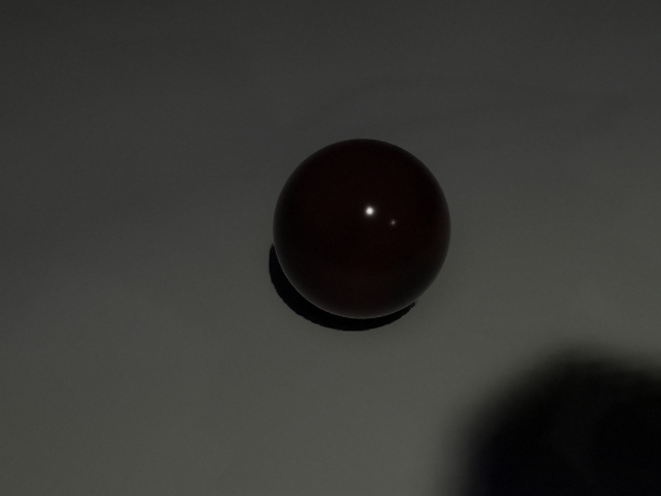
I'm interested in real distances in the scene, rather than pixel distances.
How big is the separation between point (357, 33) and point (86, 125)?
0.145 m

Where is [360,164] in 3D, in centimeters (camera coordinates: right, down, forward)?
(0.8, -2.1, 14.8)

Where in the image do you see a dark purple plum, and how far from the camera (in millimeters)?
(369, 215), 143 millimeters

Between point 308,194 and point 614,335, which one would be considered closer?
point 308,194

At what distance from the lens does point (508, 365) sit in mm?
165

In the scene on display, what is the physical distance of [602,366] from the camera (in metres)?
0.164

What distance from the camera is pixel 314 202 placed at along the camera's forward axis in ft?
0.482

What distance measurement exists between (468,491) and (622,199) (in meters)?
0.128

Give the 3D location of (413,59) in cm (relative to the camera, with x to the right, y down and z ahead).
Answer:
(4.1, -9.3, 28.6)

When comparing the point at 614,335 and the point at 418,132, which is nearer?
the point at 614,335

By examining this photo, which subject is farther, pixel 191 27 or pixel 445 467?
pixel 191 27

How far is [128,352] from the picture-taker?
170 millimetres

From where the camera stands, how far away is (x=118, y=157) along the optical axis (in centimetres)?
23.5

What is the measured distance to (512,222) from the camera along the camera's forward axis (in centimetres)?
20.5

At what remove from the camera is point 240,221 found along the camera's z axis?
208mm

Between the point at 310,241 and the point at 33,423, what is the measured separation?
0.292 feet

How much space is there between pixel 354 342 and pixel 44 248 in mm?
113

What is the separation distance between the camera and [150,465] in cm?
14.6
